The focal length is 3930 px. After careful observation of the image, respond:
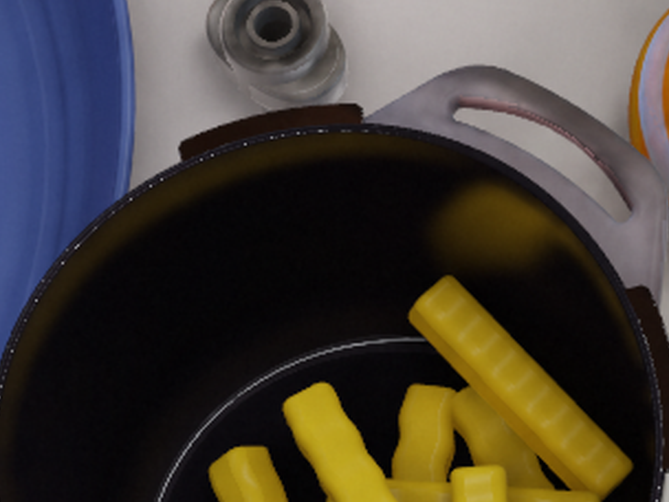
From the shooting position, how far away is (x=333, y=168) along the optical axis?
26.71 inches

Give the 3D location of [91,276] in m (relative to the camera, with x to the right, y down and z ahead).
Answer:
(-0.042, 0.004, 0.673)

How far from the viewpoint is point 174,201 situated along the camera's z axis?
673 millimetres

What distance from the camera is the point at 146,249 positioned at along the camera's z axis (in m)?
0.68

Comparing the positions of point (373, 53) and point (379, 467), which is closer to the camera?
point (379, 467)

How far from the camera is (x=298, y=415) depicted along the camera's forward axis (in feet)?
2.30

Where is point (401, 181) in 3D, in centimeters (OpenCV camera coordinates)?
(1.2, -1.2, 68.2)

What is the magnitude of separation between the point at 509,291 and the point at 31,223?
0.09 metres

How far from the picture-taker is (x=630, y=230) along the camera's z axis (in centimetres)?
65.8

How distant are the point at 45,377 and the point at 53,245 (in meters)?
0.07

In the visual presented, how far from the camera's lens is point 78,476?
2.302ft

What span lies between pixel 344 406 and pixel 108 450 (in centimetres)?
4.6

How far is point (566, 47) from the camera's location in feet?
2.48

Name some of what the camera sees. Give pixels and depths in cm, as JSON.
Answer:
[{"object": "small grey knob", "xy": [247, 42], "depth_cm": 74.6}]

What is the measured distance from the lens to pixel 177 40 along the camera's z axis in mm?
764

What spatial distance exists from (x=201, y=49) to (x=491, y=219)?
99mm
